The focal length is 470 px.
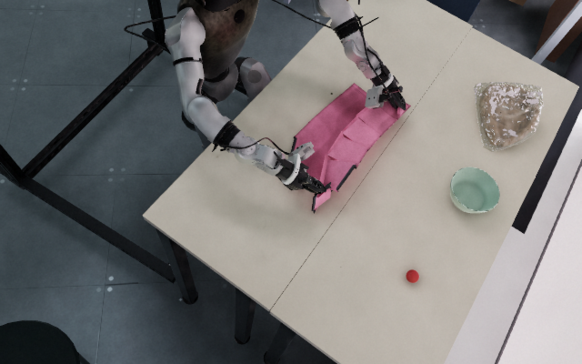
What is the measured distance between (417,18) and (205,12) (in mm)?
836

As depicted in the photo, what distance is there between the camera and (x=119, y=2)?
2.547 m

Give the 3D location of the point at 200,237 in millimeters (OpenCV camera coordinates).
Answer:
(-226, 140, 1173)

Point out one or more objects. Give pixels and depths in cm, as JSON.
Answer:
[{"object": "clear plastic package", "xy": [505, 127], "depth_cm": 138.2}, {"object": "green bowl", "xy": [481, 196], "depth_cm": 130.5}]

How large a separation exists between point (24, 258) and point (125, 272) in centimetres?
40.0

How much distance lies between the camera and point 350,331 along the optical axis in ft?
3.633

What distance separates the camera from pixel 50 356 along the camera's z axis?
4.215ft

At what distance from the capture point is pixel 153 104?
2.269 meters

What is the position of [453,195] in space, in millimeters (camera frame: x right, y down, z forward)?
(430, 35, 1243)

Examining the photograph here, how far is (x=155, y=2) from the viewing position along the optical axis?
2.061 meters

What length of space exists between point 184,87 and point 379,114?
0.564m

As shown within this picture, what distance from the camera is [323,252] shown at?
1190 millimetres

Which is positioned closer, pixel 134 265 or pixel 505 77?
pixel 505 77

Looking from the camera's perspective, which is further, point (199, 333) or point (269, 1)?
point (269, 1)

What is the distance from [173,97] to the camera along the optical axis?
2.299 metres

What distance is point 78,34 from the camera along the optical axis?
2416mm

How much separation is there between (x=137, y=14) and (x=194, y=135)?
32.79 inches

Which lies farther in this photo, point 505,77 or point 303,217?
point 505,77
